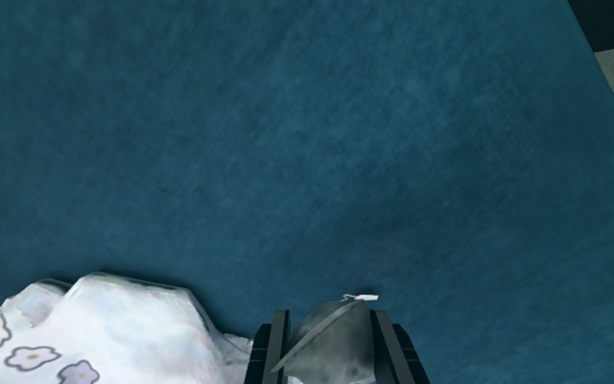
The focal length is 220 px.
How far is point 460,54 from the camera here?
0.463ft

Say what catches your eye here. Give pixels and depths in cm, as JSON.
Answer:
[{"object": "tea bag", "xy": [322, 356], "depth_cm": 8.0}]

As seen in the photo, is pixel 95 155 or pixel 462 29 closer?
pixel 462 29

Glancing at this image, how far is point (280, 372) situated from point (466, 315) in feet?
0.804

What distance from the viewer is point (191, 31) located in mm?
137

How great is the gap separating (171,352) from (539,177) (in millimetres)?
358

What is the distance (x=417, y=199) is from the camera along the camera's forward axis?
0.179 m

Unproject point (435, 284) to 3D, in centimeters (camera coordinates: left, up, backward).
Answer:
(-12.6, -9.1, -21.3)

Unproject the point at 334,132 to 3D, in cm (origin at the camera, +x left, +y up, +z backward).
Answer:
(-2.0, 4.4, -15.9)

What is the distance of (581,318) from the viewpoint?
22.9 centimetres

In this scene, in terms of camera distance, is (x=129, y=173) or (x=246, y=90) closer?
(x=246, y=90)

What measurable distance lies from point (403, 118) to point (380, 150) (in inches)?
1.05

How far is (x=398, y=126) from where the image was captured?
0.158 meters

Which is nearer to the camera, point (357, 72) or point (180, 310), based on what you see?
point (357, 72)

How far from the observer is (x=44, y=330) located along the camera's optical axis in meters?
0.190

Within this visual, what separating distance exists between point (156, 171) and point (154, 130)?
0.032m

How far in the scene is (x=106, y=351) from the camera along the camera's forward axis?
0.686ft

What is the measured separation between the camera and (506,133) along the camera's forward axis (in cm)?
16.0
